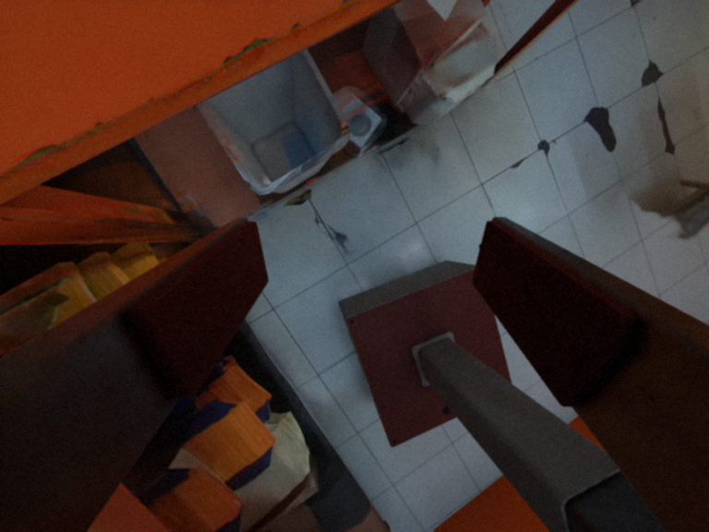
Prompt: For alignment with point [447, 4], what lateral step should the arm take? (in cm)
Response: Around 9.5cm to the right.

Prompt: I'm the arm. In my wrist camera, how far is point [447, 4] above or below where I'm pointing? (in cm)
Response: Roughly 16.8cm up.

Prompt: how far till the fingertips are even with point [447, 4]
(in cm)
Response: It's 33.6cm.

